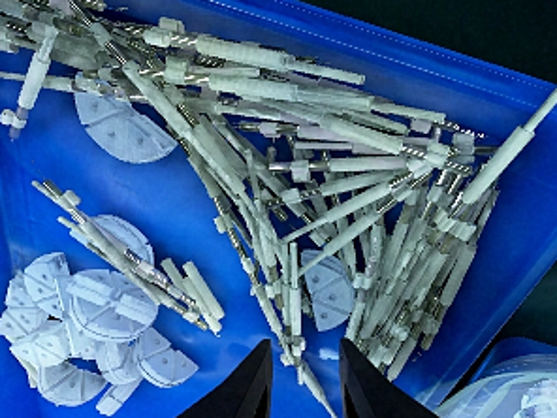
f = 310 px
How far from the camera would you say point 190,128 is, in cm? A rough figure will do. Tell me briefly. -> About 11 cm from the camera.
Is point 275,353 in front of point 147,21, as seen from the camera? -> no
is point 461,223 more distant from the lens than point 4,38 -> no
